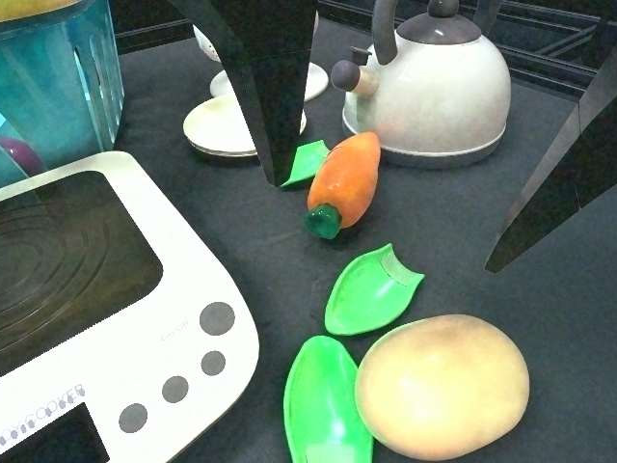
The range from the camera to the husk leaf seen at (381, 277) is 17.9 centimeters.
As for the toy carrot seen at (356, 177) and the spot at (165, 63), the farther away is the spot at (165, 63).
Between the spot at (569, 42) and the kettle lid seen at (448, 22), the one lying at greater depth is the spot at (569, 42).
In this image, the spot at (270, 212) is behind the spot at (316, 414) by roughly 8.9 centimeters.
The range from the camera to the spot at (576, 354) is 15.0 centimeters.
Comparing the spot at (181, 204) and the spot at (93, 343), the smaller distance from the camera belongs to the spot at (93, 343).
The toy carrot seen at (356, 177) lies at a distance from the husk leaf seen at (381, 277) of about 5.6 centimeters.
